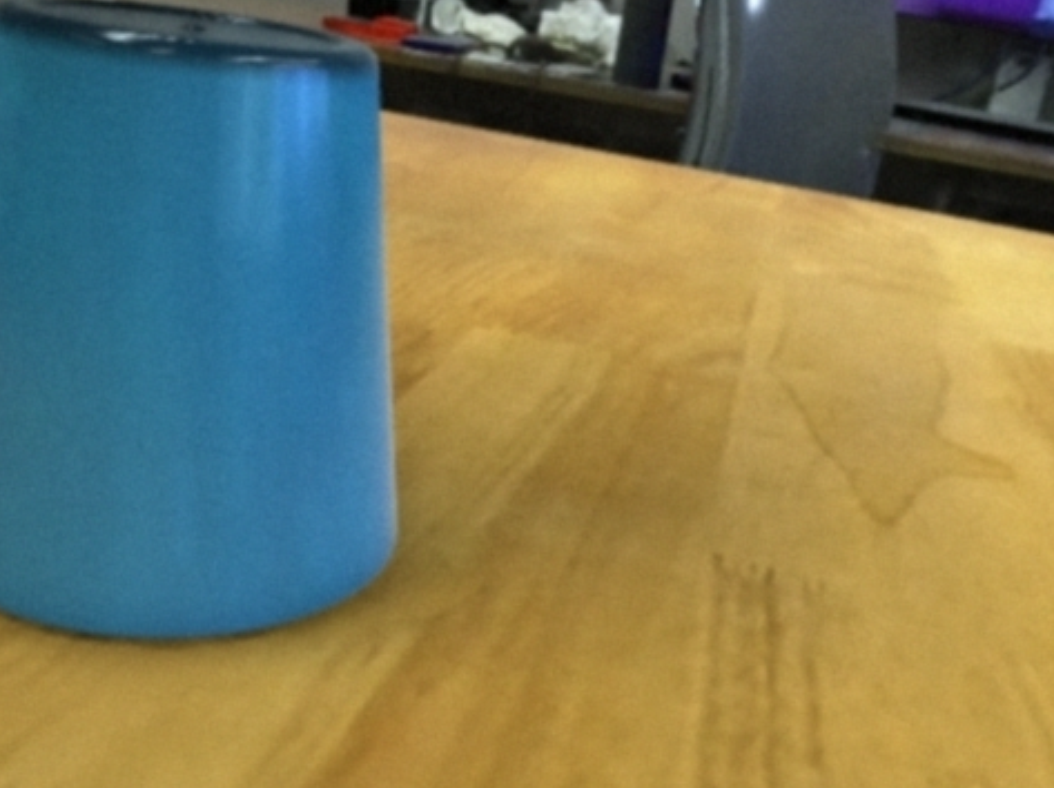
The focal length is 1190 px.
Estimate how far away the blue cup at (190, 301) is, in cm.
17.9
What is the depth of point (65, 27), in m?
0.15
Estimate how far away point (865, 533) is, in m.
0.25
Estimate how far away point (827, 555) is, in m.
0.24
